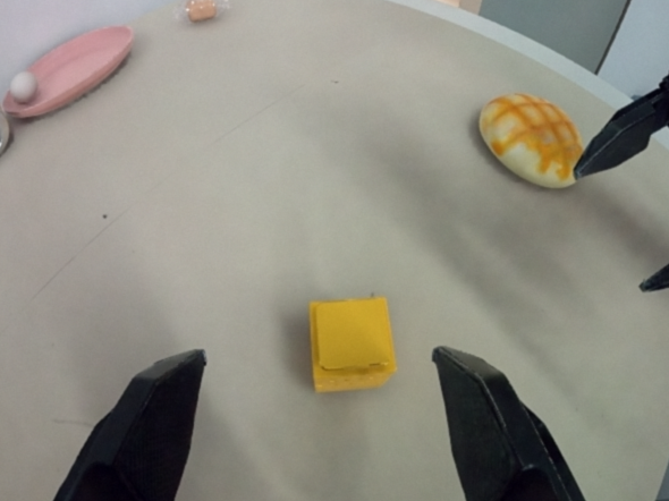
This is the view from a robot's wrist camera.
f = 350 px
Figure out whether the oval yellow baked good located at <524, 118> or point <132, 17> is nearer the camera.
the oval yellow baked good located at <524, 118>
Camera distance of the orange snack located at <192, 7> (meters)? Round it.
~0.36 meters
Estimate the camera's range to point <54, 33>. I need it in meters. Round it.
~0.32 meters
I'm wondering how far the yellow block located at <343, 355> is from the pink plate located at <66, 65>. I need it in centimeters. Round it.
~52 centimeters
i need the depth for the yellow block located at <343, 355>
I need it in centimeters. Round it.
~13 centimeters
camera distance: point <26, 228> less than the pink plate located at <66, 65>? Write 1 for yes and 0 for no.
1
